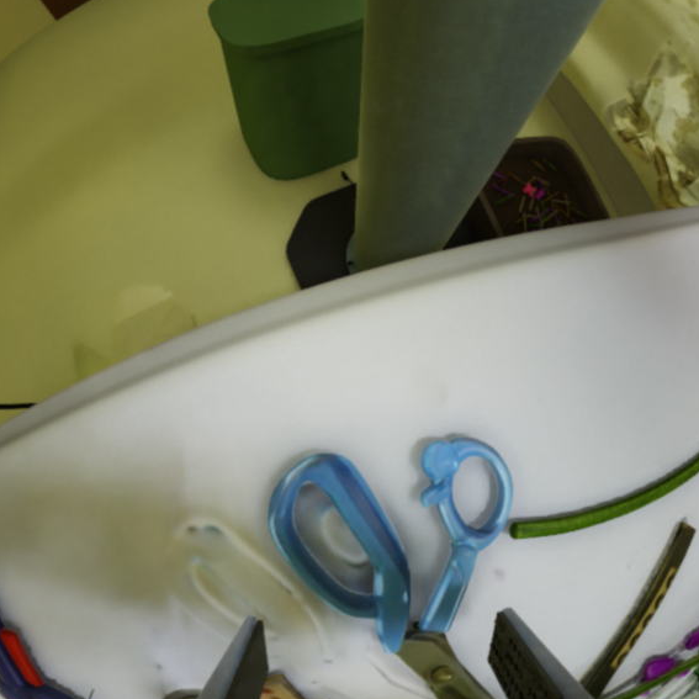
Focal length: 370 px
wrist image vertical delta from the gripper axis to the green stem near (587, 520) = up: 35mm
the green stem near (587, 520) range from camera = 131mm
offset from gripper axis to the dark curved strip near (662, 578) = right: 161mm, down: 13mm
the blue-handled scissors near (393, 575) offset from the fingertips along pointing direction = 17mm
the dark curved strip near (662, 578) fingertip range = 164mm
